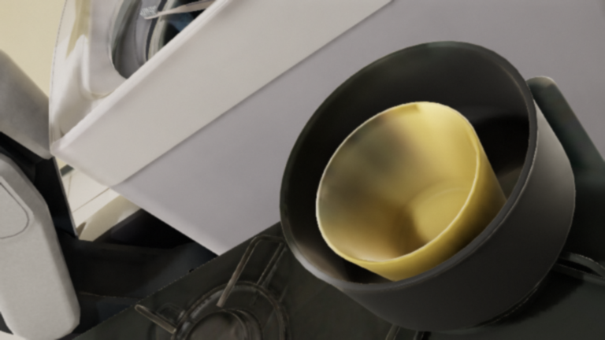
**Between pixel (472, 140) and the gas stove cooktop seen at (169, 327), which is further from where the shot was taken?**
The gas stove cooktop seen at (169, 327).

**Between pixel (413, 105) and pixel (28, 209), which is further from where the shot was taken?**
Pixel (28, 209).

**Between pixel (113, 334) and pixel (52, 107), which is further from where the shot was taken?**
Pixel (52, 107).

